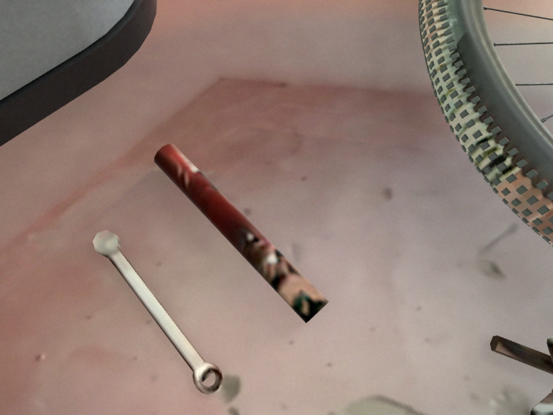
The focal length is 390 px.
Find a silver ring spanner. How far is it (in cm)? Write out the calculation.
Location: (109, 240)
Opposite edges: (100, 232), (217, 391)
Span in pixels = sqrt((217 - 100)^2 + (391 - 232)^2) = 197 px
Physical span: about 19.5 cm
Distance from the camera = focal length * physical span / span in pixels = 390 * 19.5 / 197 = 38.6 cm
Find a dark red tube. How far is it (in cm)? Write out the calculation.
Location: (207, 196)
Opposite edges: (158, 151), (317, 312)
Span in pixels = sqrt((317 - 158)^2 + (312 - 151)^2) = 226 px
Physical span: about 23.2 cm
Distance from the camera = focal length * physical span / span in pixels = 390 * 23.2 / 226 = 40.0 cm
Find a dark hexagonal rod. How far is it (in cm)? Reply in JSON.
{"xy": [507, 348], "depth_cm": 35.1}
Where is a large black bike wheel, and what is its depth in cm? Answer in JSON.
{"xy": [485, 97], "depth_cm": 37.5}
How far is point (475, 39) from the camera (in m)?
0.40
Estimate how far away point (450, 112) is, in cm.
39.8
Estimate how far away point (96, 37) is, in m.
0.41
